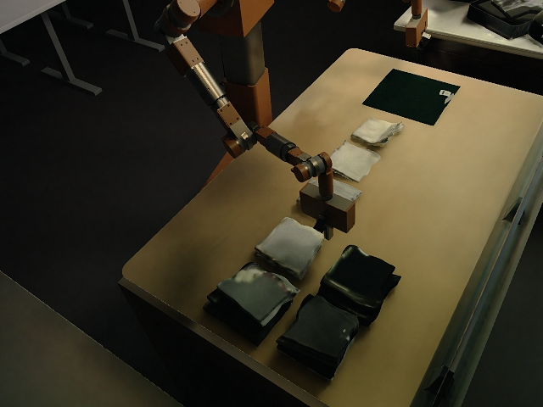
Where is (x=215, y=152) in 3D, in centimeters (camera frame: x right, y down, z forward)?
(-35.3, -32.1, 292.0)

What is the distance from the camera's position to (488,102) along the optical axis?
187.5 cm

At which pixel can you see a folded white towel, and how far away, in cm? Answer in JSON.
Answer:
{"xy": [342, 158], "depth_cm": 168.2}

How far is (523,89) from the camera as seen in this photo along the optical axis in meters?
2.169

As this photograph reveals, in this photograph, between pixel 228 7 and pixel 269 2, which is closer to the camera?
pixel 228 7

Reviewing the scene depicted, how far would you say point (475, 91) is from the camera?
1.931 meters

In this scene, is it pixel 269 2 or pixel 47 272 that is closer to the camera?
pixel 269 2

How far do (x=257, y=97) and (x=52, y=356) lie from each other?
3.690 feet

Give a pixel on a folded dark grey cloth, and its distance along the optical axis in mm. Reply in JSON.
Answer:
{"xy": [320, 342], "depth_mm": 1120}

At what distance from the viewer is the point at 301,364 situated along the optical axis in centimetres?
118.6

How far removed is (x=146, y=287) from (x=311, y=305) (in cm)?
51.2

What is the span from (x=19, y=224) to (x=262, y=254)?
6.044 feet

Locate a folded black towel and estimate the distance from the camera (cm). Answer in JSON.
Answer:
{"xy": [361, 287], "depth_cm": 126.5}

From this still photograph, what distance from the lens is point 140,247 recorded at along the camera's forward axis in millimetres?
2446

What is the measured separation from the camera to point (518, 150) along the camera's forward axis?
5.493 feet

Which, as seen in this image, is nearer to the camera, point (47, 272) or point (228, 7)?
point (228, 7)

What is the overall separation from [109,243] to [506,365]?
1.958 metres

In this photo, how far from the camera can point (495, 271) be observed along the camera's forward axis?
2.924 feet

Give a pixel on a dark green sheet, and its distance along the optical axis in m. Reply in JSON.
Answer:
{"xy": [417, 97], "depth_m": 1.926}

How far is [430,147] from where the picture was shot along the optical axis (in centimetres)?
171.9

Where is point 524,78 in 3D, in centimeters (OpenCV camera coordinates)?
(115.8, -57.2, 213.2)
